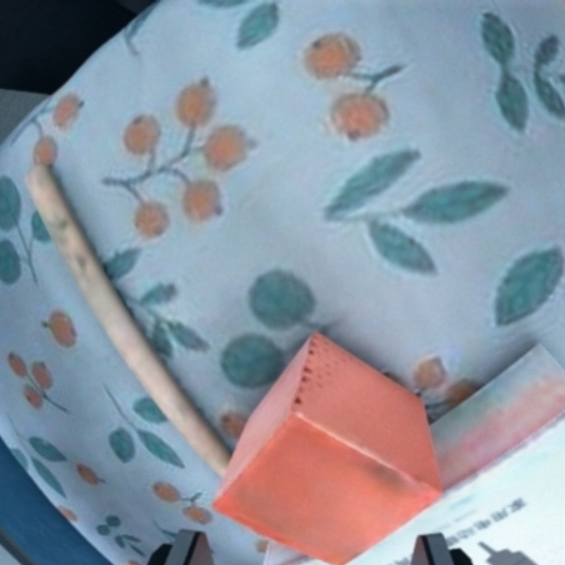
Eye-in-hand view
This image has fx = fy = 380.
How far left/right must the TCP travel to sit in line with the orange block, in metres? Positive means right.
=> +0.007
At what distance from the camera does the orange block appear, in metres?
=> 0.121
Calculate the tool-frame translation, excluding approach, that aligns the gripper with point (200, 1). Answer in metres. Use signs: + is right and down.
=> (-0.054, -0.201)
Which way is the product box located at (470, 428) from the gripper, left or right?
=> right
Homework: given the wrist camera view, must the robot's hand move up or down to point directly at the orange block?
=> up
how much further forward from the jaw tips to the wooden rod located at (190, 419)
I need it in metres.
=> 0.099
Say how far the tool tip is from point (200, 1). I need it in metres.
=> 0.228
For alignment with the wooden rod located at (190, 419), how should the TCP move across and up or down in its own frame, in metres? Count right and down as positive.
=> (-0.069, +0.014)
